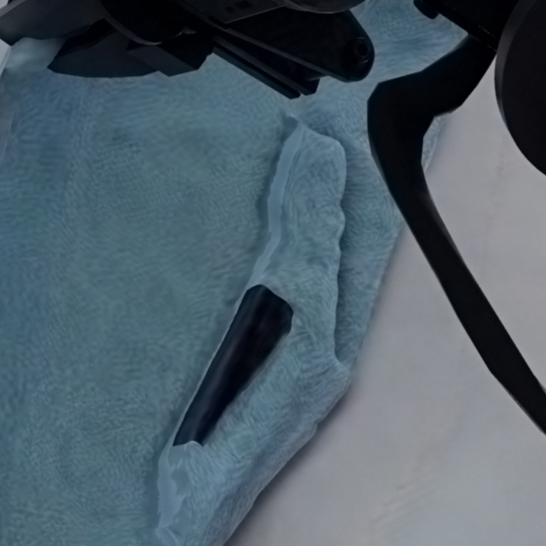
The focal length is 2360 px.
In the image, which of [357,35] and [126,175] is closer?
[357,35]

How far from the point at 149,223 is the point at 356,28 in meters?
0.151

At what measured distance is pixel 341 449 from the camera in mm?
644

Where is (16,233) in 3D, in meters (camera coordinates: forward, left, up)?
(0.658, 0.071, 0.011)

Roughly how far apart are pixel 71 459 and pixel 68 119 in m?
0.103

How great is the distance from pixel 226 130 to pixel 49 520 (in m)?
0.127

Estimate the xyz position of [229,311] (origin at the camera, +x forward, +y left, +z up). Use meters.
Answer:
(0.650, 0.012, -0.010)

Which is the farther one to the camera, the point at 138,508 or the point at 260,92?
the point at 260,92

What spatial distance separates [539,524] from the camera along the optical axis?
2.099ft

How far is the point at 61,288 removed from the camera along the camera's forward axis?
2.132 ft

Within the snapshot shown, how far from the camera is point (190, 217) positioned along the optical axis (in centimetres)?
66.4

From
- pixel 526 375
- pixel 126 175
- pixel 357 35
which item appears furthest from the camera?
pixel 126 175

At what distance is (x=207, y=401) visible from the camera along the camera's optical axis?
2.061 feet

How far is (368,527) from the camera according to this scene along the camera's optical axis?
63.5 cm

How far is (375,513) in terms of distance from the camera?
637 mm

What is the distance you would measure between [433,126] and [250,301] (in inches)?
3.40

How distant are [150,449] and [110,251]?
2.34 inches

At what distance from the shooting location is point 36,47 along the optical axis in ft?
1.782

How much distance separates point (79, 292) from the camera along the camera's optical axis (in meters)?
0.650

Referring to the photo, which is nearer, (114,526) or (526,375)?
(526,375)

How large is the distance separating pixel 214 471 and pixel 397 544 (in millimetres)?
55

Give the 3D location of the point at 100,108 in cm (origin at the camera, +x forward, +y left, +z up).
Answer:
(67.8, 4.9, 4.7)

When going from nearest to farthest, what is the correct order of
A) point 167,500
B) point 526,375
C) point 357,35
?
point 526,375 → point 357,35 → point 167,500
